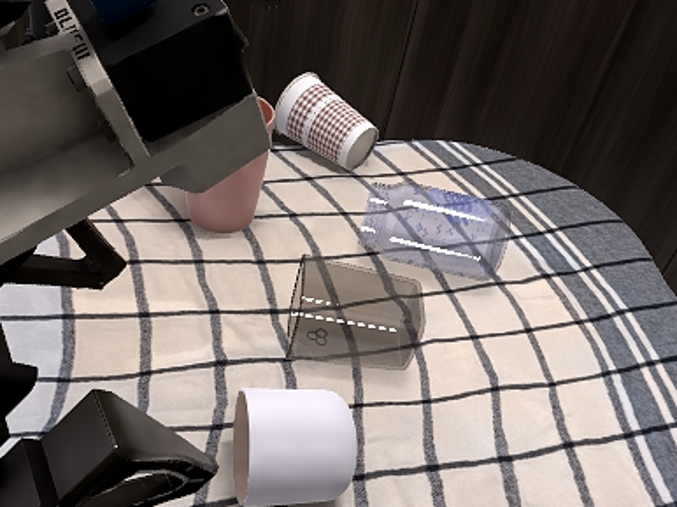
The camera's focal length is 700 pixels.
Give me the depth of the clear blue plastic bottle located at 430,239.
about 23.2 inches

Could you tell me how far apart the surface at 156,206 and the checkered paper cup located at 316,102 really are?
about 7.9 inches

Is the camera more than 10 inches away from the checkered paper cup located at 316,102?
yes

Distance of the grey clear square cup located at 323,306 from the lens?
about 18.9 inches

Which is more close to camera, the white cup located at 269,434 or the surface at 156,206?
the white cup located at 269,434

